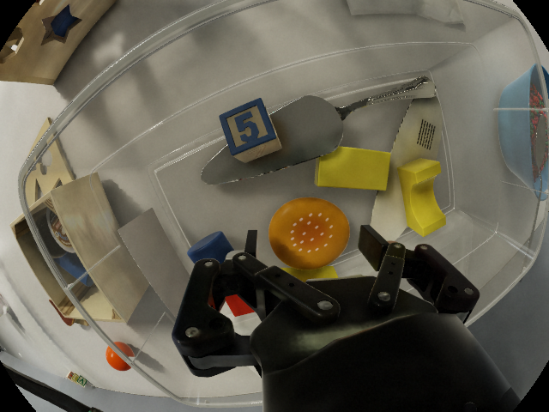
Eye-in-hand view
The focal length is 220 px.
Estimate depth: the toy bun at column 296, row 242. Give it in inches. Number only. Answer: 6.7
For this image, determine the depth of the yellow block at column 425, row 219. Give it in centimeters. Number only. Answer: 15.9
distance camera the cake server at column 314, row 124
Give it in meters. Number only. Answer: 0.149
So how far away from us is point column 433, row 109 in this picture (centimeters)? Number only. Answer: 15.0
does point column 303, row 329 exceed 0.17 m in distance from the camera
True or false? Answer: false
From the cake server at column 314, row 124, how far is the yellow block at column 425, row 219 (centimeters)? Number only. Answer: 12.6
